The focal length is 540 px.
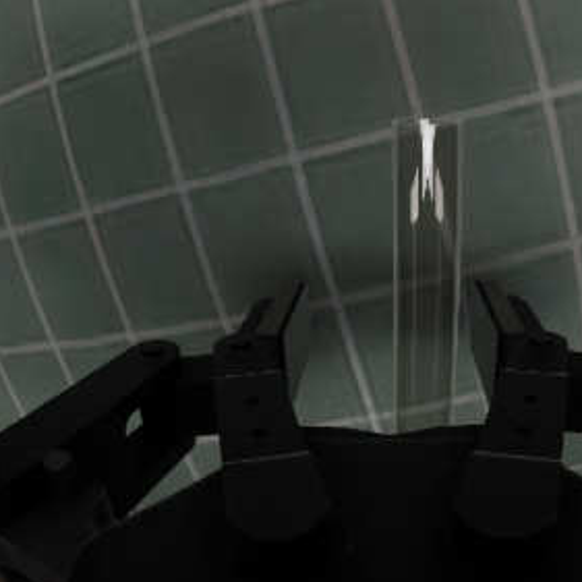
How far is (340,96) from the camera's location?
0.482ft

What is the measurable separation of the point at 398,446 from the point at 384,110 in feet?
0.326

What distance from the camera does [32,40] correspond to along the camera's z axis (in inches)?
6.29

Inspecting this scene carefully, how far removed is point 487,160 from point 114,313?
5.40 inches

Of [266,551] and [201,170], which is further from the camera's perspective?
[201,170]

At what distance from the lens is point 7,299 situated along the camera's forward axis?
202 millimetres

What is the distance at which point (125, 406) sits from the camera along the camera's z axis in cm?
9.9

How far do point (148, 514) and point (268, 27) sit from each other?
130 millimetres

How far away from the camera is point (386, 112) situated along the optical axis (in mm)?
146

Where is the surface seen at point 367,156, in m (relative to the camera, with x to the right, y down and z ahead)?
(0.022, -0.039, 0.152)

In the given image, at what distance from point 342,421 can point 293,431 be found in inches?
4.47

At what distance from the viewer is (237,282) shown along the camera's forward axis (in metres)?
0.176

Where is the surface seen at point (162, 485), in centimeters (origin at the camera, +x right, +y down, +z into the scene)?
(-5.6, 8.5, 22.1)

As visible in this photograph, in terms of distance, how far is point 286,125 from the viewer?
15.3 cm

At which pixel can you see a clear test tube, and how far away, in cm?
[415,303], 14.7 cm

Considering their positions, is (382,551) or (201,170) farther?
(201,170)

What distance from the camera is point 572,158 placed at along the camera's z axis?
0.460 ft
